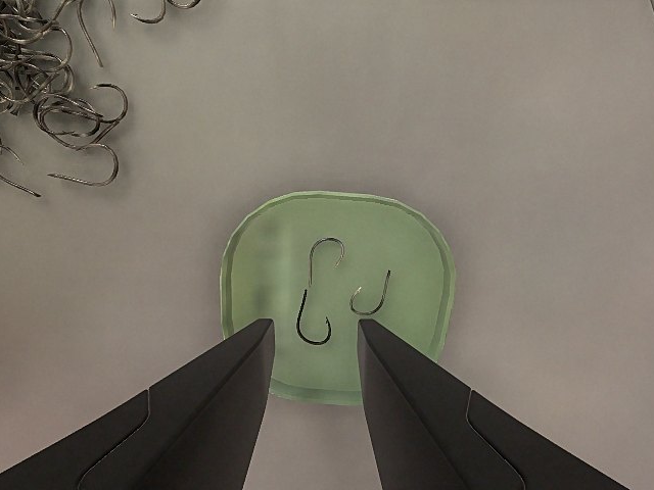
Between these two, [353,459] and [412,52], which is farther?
[353,459]

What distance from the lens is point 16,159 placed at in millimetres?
75

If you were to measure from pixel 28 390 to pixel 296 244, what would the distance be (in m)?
0.111

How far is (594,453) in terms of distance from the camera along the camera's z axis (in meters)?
0.100

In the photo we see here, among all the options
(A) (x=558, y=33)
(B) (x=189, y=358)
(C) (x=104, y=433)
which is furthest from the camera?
(B) (x=189, y=358)

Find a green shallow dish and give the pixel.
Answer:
(252, 287)

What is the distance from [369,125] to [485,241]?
0.154 ft

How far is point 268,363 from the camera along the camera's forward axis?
66 millimetres

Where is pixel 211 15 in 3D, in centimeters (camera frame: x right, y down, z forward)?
(-2.8, -5.6, 6.7)

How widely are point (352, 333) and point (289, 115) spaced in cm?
6.5

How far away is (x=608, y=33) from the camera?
6.7cm

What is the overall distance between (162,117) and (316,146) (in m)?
0.041

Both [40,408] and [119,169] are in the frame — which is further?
[40,408]

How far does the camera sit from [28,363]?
0.094m

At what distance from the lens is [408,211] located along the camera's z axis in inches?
2.83

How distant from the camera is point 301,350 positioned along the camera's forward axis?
8.8 cm

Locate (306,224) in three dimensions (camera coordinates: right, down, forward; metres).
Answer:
(-0.006, -0.006, 0.077)

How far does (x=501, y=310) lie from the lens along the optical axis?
0.086m
